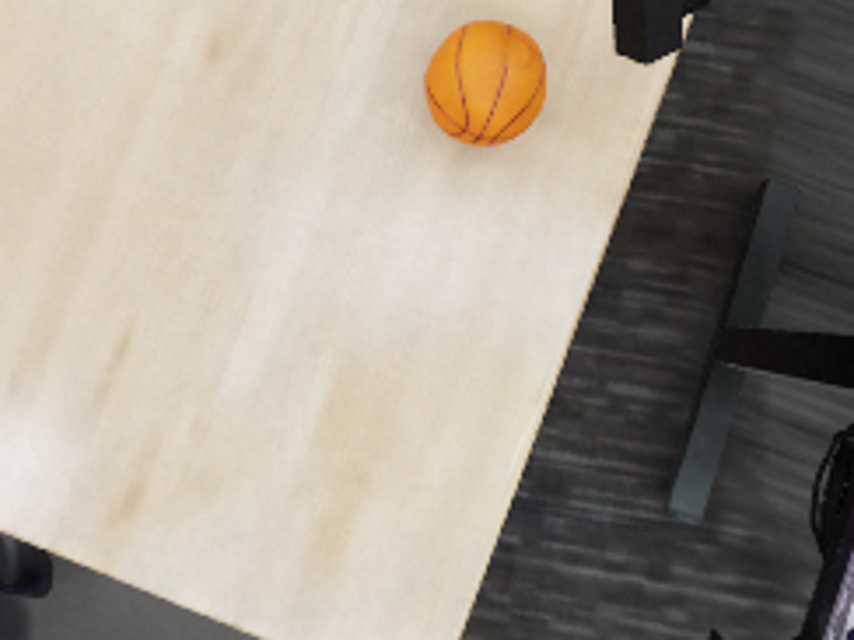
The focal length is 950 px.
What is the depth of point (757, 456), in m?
1.666
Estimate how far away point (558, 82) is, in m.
0.716
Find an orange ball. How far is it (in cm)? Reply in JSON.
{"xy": [505, 71], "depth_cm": 63.5}
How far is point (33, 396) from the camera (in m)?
0.731
